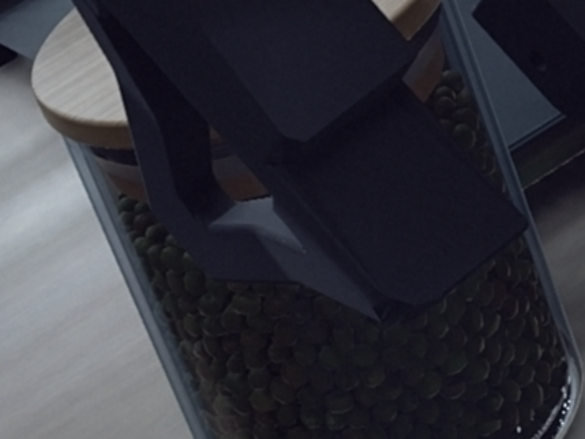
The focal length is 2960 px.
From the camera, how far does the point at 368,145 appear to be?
0.33 metres

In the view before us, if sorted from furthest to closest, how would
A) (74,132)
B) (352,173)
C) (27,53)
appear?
(27,53), (74,132), (352,173)

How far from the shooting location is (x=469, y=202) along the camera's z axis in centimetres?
32.8

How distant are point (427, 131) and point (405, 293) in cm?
2.0

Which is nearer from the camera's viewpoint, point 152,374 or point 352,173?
point 352,173

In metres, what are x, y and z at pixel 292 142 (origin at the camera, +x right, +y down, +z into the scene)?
(0.000, -0.008, 0.319)

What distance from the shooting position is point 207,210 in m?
0.39

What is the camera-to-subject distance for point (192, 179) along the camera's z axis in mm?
383

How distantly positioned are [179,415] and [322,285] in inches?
7.41

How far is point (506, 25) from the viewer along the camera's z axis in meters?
0.32

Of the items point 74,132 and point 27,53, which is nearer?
point 74,132

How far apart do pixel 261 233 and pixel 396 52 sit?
0.04m

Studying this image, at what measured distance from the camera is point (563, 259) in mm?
533

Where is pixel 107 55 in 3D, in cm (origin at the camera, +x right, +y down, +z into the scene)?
(-2.3, -2.0, 36.3)

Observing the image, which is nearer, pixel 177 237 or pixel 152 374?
pixel 177 237

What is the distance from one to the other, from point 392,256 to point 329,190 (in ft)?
0.03

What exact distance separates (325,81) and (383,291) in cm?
2.4

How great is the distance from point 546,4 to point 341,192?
3.3 centimetres

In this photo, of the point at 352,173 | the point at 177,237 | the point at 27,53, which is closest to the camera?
the point at 352,173

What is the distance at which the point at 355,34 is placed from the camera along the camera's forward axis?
0.33 meters

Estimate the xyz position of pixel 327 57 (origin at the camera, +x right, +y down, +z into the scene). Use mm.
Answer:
(4, -18, 323)

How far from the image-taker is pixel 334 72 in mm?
323

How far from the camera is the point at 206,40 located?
31.9cm
